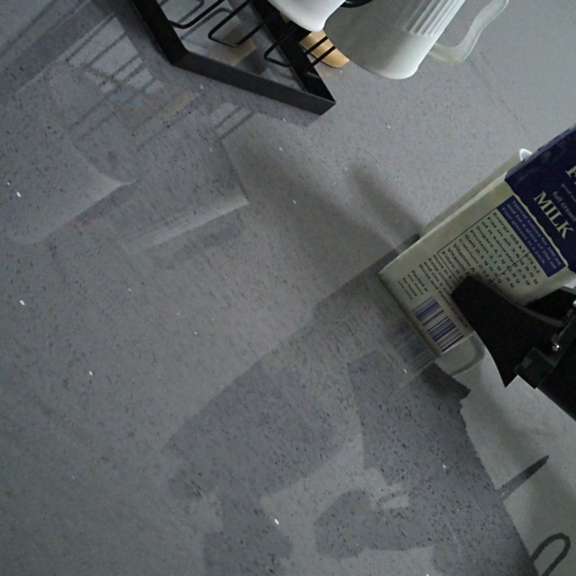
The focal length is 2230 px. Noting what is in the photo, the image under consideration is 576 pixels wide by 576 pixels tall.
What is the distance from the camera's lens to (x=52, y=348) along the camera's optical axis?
1.03 m

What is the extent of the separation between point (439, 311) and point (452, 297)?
20mm

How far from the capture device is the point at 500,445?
1.47 metres

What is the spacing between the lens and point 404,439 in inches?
52.43

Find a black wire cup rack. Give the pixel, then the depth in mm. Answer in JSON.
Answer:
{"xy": [271, 15], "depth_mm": 1487}

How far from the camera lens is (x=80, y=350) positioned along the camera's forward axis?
3.456 feet

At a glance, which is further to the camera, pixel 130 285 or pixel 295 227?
pixel 295 227

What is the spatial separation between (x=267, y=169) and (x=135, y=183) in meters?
0.21

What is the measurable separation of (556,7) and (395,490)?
1.49 meters

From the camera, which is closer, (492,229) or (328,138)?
(492,229)

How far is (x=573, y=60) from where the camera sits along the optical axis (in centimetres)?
254.2

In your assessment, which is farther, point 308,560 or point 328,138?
point 328,138

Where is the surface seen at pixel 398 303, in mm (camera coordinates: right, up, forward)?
(74, -10, 1484)

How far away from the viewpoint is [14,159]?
112.8cm

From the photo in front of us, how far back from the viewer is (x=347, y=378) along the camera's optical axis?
4.322 ft

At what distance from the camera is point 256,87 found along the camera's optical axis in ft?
4.94

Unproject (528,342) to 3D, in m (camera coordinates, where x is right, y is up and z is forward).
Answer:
(0.155, -0.035, 1.438)

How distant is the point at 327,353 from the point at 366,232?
0.721 feet
